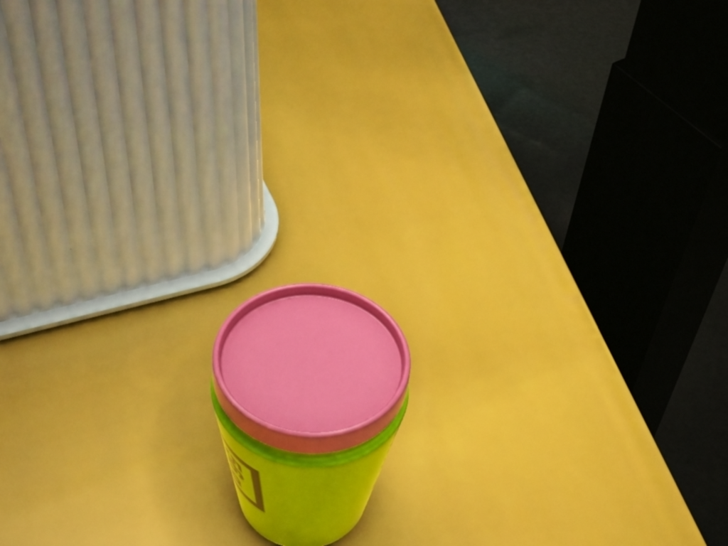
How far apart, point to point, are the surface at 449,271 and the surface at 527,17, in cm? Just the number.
145.8
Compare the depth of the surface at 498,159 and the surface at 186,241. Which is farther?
surface at 498,159
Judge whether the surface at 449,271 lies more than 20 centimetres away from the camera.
yes
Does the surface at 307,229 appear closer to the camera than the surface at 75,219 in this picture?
no
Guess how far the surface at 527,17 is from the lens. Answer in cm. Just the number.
179.6
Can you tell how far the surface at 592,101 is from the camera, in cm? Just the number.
167.4
